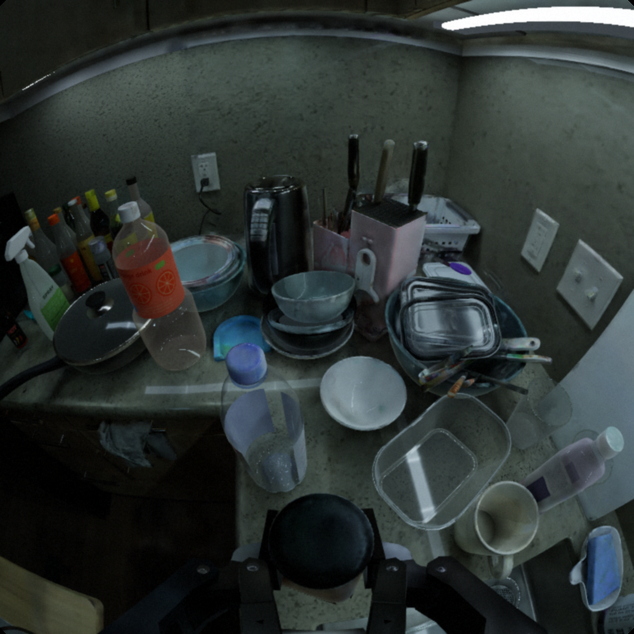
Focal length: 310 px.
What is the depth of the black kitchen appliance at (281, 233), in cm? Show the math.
Real size ~ 13.6 cm
Endpoints: (245, 236), (310, 231)
Size in the image = sqrt((310 - 245)**2 + (236 - 231)**2) = 65 px
Depth = focal length * real size / size in the image = 310 * 13.6 / 65 = 64.9 cm
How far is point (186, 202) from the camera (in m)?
0.82
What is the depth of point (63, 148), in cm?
60.0
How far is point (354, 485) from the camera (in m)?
0.38
